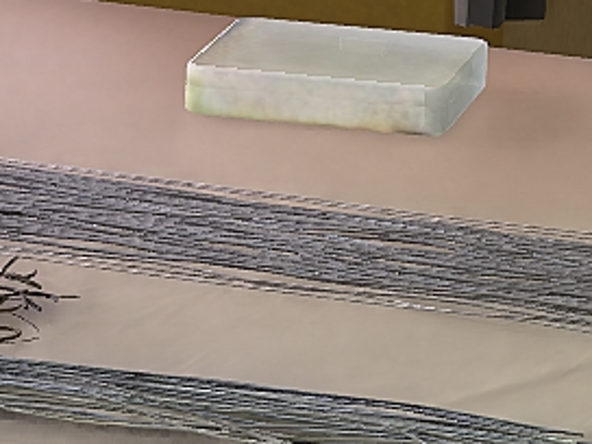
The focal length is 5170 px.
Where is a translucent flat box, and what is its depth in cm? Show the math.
Pixel: (312, 79)
Edge pixels: (189, 62), (480, 89)
Apparent span = √((480 − 189)² + (89 − 62)²) = 292 px
Physical span ≈ 8.6 cm
Depth = focal length × physical span / apparent span = 5170 × 8.6 / 292 = 152.3 cm
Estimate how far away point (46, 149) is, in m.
1.400
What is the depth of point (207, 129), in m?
1.433
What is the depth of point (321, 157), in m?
1.410
